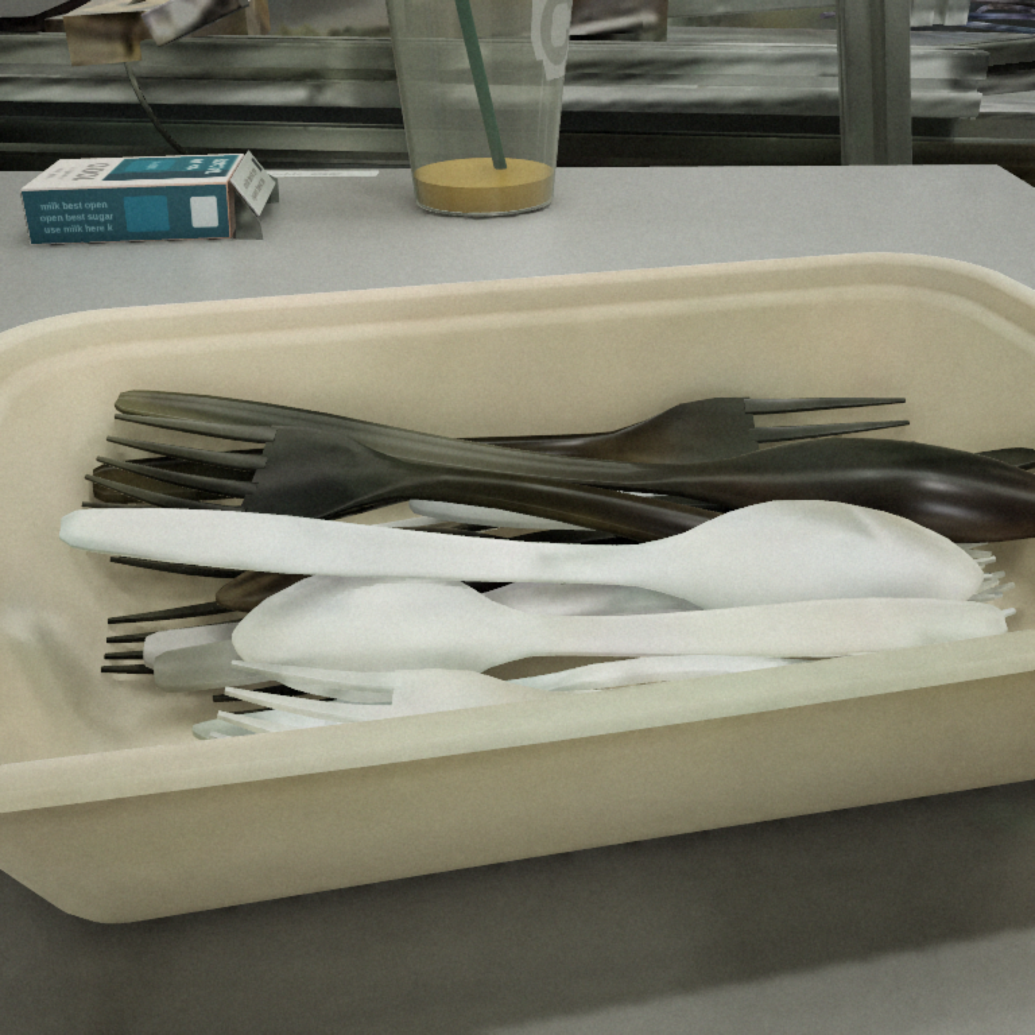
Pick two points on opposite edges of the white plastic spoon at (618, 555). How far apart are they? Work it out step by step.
True size ≈ 13.5 cm
Edges: (174, 561), (966, 552)
Size in the image = √((966 − 174)² + (561 − 552)²) = 792 px
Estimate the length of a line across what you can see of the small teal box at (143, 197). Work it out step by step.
True size ≈ 11.6 cm
Edges: (21, 201), (278, 194)
Size in the image = √((278 − 21)² + (201 − 194)²) = 257 px
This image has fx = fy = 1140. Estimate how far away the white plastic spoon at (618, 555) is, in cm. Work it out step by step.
Distance from the camera = focal length × true size ÷ size in the image = 1140 × 13.5 ÷ 792 = 19.4 cm
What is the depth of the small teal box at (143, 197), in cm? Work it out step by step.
Distance from the camera = focal length × true size ÷ size in the image = 1140 × 11.6 ÷ 257 = 51.5 cm
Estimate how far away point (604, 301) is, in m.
0.26
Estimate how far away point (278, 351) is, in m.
0.24
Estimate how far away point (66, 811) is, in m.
0.13
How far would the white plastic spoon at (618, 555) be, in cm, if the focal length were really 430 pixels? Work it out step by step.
Distance from the camera = focal length × true size ÷ size in the image = 430 × 13.5 ÷ 792 = 7.3 cm
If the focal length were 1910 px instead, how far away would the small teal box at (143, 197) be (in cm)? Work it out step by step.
Distance from the camera = focal length × true size ÷ size in the image = 1910 × 11.6 ÷ 257 = 86.2 cm
